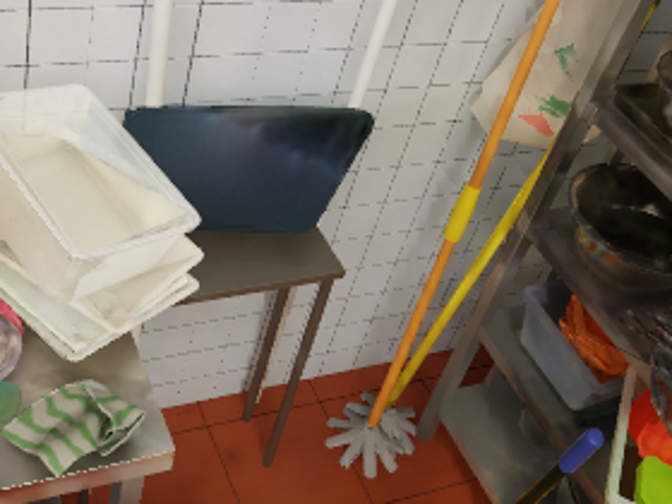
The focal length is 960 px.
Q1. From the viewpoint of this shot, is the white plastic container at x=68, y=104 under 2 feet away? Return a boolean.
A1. false

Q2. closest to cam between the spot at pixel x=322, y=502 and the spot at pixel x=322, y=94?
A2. The spot at pixel x=322, y=94 is in front.

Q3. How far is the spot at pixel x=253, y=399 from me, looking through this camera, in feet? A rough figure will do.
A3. Estimated at 7 feet.

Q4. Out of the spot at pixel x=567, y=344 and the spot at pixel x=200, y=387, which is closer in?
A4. The spot at pixel x=567, y=344 is the nearer one.

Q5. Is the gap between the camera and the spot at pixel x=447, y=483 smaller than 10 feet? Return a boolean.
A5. true

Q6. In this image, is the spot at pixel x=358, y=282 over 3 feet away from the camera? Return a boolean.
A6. true

